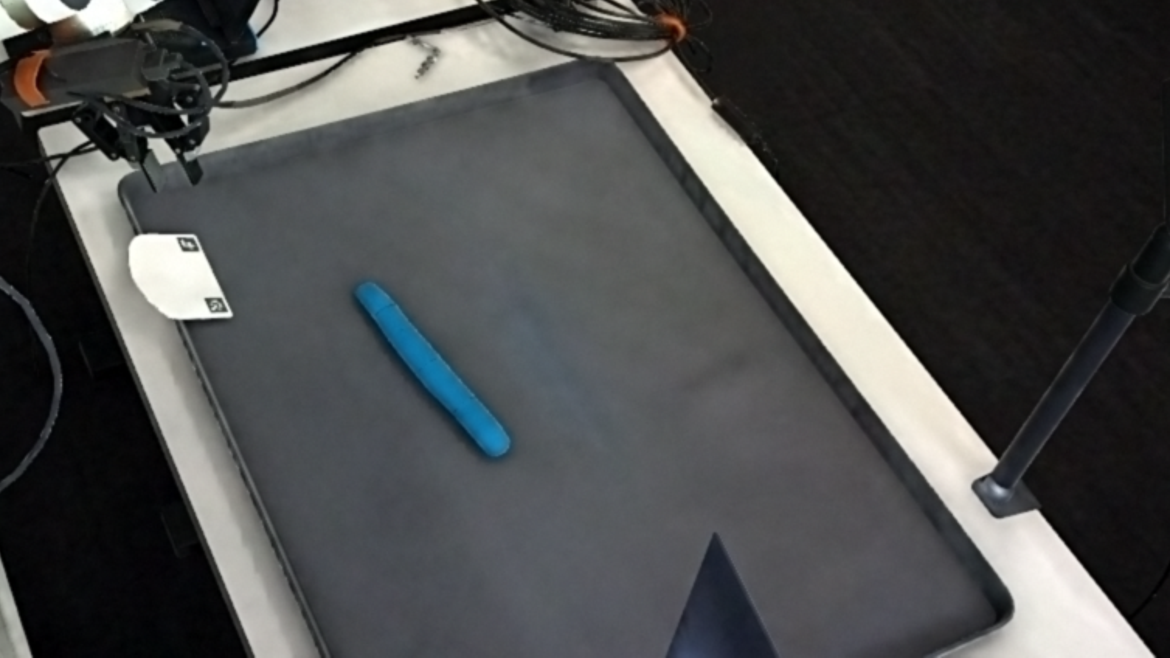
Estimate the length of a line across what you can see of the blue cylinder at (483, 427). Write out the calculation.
Real span: about 6.3 cm
Edges: (462, 403), (504, 451)
Span in the image = sqrt((504 - 462)^2 + (451 - 403)^2) = 64 px
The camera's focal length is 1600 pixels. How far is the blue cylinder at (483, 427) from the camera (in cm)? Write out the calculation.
Distance from the camera = focal length * real span / span in the image = 1600 * 6.3 / 64 = 157.5 cm
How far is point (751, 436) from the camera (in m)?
1.602
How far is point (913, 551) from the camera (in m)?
1.528
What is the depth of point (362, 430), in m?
1.569
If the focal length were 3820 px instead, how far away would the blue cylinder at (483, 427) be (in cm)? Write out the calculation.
Distance from the camera = focal length * real span / span in the image = 3820 * 6.3 / 64 = 376.0 cm
